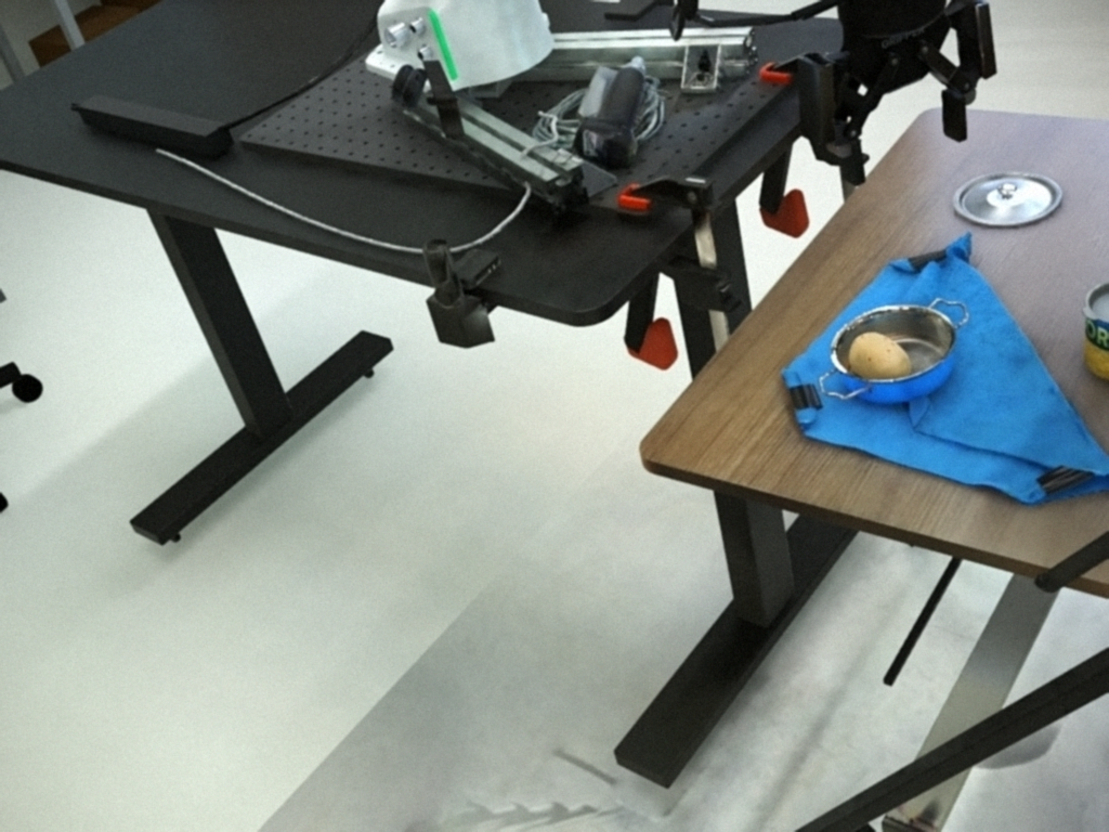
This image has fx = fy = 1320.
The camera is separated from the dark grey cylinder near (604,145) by 130 cm.
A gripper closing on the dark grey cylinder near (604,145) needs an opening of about 6 cm.
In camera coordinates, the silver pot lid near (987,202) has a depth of 127 cm.
